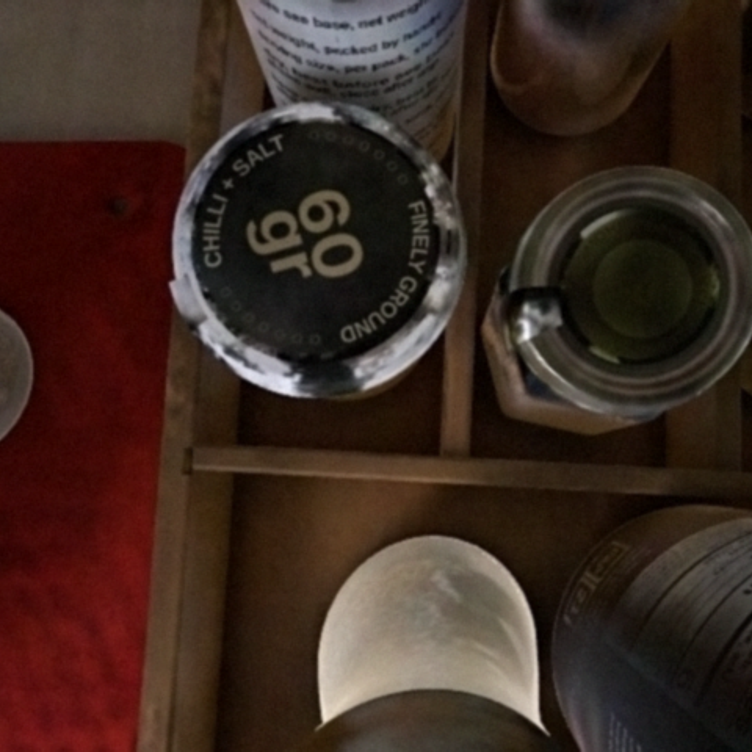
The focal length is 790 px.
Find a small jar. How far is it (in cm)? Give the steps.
Pixel: (583, 350)
Endpoints: (589, 177), (652, 419)
Size in pixels = sqrt((652 - 589)^2 + (419 - 177)^2) = 250 px
True size ≈ 4.9 cm
Distance from the camera = focal length * true size / size in pixels = 790 * 4.9 / 250 = 15.5 cm
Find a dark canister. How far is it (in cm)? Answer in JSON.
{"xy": [665, 650], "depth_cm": 12.7}
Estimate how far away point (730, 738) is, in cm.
9.5
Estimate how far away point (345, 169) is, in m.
0.15
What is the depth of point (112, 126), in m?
0.24
